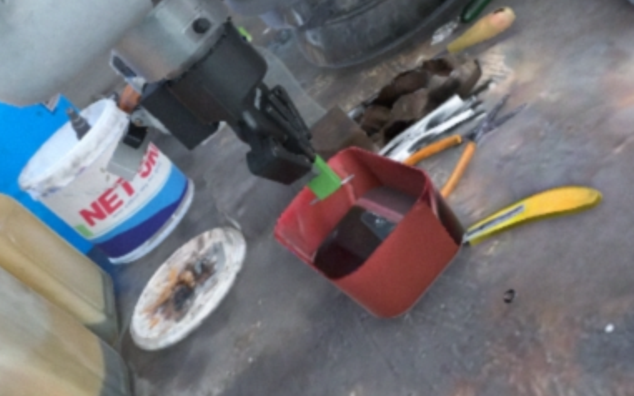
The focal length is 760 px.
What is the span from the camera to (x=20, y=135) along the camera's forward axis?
130.3cm

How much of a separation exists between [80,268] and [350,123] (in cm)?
46.4

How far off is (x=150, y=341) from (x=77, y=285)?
170 millimetres

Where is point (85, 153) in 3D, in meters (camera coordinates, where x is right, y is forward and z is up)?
(-0.325, 1.108, 0.064)

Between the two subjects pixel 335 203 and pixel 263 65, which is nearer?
pixel 263 65

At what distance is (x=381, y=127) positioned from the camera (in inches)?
36.38

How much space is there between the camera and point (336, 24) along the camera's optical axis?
1080 millimetres

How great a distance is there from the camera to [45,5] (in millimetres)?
440

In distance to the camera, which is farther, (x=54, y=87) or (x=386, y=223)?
(x=386, y=223)

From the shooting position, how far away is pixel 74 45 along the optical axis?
46.0 cm

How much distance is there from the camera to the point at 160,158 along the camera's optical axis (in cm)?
120.4

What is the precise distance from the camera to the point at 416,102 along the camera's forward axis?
870mm

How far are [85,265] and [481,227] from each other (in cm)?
66.5

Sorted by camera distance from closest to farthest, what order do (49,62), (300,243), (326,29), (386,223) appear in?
1. (49,62)
2. (386,223)
3. (300,243)
4. (326,29)

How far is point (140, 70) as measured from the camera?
592 millimetres

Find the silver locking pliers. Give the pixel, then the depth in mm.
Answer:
(406, 140), 853 mm

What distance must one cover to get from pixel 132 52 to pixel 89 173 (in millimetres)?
577

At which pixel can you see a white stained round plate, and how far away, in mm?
(178, 306), 977 mm

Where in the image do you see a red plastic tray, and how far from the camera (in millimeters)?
(385, 292), 642 millimeters

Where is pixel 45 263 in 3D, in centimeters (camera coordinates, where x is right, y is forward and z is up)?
(-35.1, 103.3, -8.4)
